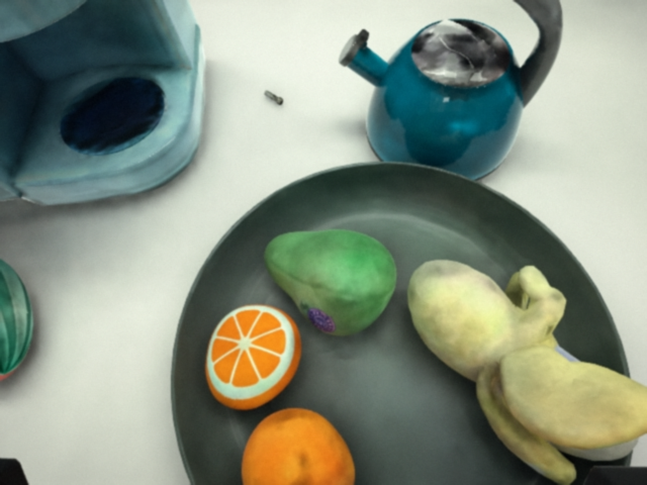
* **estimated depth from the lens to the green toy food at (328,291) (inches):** 8
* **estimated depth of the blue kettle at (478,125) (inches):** 10
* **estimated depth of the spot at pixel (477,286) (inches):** 8
